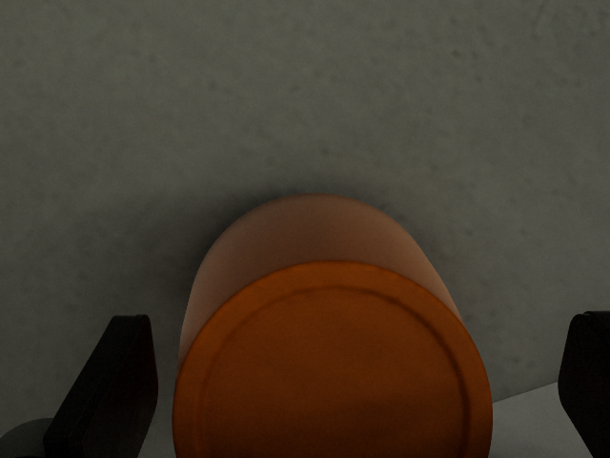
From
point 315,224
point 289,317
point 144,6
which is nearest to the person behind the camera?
point 289,317

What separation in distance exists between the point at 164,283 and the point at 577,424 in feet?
0.37

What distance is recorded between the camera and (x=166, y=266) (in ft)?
0.55

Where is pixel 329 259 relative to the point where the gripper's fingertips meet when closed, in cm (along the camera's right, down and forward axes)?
(-0.7, -1.5, -4.0)

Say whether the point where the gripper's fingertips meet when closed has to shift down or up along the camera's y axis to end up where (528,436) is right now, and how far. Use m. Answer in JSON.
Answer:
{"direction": "down", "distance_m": 0.102}

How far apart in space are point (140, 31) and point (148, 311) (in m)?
0.08

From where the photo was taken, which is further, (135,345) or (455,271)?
(455,271)

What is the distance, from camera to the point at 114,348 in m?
0.10

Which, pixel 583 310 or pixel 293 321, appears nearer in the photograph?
pixel 293 321

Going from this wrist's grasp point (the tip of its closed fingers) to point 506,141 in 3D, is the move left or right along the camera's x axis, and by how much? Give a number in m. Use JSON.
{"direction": "right", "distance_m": 0.048}

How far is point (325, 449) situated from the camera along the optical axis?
0.306 ft

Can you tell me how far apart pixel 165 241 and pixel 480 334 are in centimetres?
9.7

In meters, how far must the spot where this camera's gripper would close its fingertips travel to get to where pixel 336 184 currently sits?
0.05

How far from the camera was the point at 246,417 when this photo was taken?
0.09m

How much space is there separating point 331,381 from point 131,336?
0.04 metres

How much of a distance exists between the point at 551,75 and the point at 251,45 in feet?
0.29

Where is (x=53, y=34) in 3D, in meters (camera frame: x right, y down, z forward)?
(-0.072, -0.055, 0.165)

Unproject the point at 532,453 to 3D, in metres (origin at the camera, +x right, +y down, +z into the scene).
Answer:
(0.134, 0.132, 0.339)

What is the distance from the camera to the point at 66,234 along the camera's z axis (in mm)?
168

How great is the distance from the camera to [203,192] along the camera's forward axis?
6.61 inches

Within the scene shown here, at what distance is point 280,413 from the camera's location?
93 millimetres

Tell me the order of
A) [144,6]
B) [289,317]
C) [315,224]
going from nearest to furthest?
[289,317]
[315,224]
[144,6]

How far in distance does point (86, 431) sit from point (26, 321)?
0.10 meters

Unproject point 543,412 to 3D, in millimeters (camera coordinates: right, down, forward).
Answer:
(140, 107, 338)

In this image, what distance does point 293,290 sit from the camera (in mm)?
91

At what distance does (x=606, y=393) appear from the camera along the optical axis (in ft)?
0.34

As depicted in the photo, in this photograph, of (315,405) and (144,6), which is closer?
(315,405)
